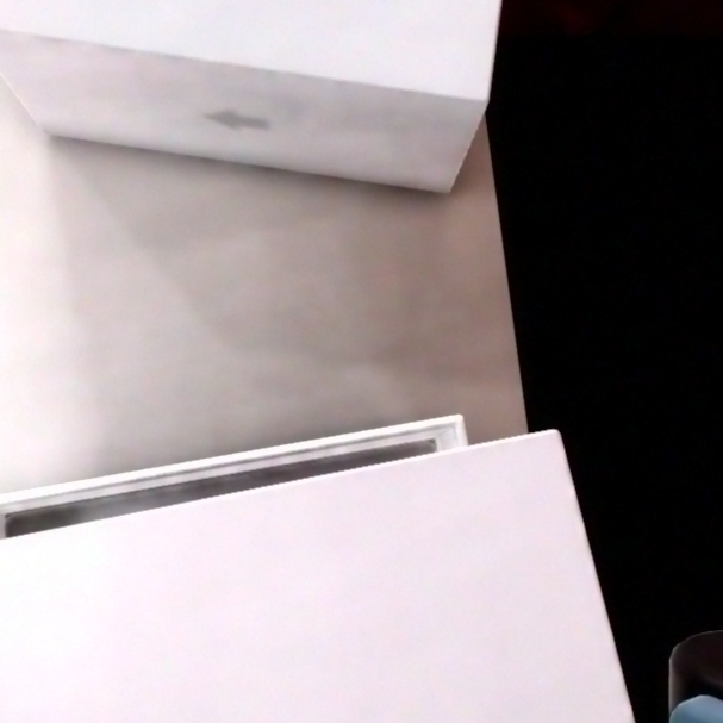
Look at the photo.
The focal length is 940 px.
Operator: Find the depth of the surface at (x=640, y=666). [millimeters]
Robot: I'd estimate 529 mm.
Operator: For this image, determine the depth of the surface at (x=53, y=686). [millimeters]
Robot: That's 103 mm.
Operator: Given 720 mm, is the surface at (x=692, y=522) nearer the camera than that?
Robot: yes
Operator: Is the surface at (x=155, y=53) more in the foreground than the surface at (x=307, y=686)?
Robot: no
